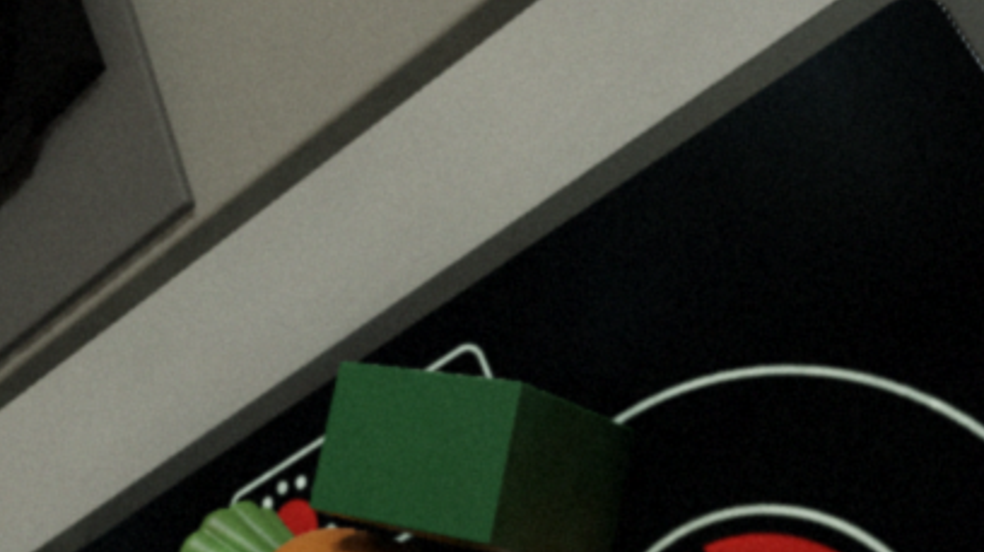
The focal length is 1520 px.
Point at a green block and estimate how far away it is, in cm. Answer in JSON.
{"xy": [495, 495], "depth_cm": 23.3}
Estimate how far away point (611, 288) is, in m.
0.273
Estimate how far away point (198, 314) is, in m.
0.344
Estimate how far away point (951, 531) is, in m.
0.227
